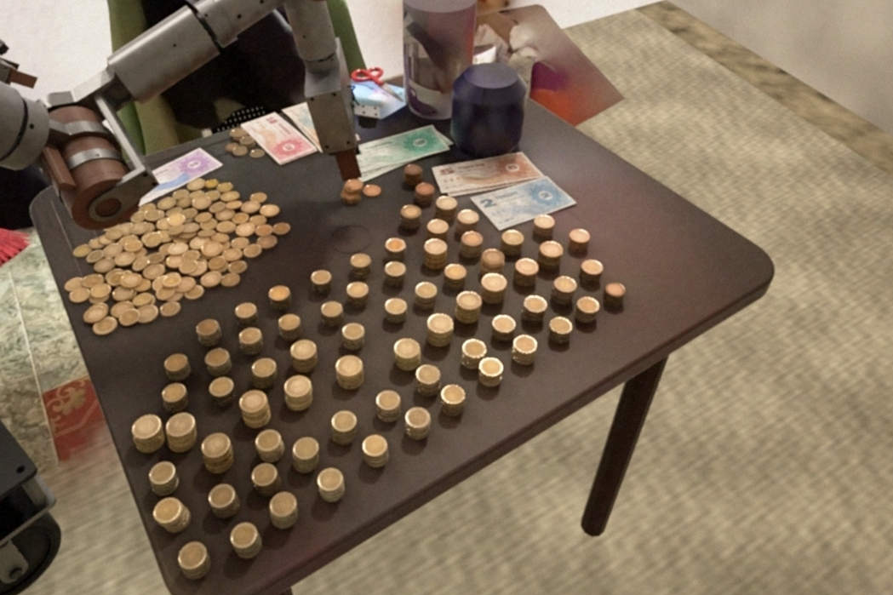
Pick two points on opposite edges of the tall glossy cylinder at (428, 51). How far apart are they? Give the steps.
True size ≈ 11.4 cm
Opposite edges: (402, 51), (474, 51)
Apparent size = 474 - 402 = 72 px
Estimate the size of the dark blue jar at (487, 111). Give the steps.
True size ≈ 14.7 cm
Opposite edges: (483, 159), (492, 62)
Apparent size = √((492 - 483)² + (159 - 62)²) = 97 px
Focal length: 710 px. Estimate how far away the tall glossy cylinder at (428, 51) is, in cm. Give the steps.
Distance from the camera = focal length · true size / apparent size = 710 · 11.4 / 72 = 112.4 cm
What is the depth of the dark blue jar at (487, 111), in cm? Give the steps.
Distance from the camera = focal length · true size / apparent size = 710 · 14.7 / 97 = 107.6 cm
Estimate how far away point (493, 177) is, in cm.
104.7
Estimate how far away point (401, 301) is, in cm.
83.6
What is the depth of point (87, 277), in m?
0.896
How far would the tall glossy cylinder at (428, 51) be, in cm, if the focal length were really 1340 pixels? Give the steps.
Distance from the camera = focal length · true size / apparent size = 1340 · 11.4 / 72 = 212.2 cm
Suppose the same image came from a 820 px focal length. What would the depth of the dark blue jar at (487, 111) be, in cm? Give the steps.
Distance from the camera = focal length · true size / apparent size = 820 · 14.7 / 97 = 124.3 cm
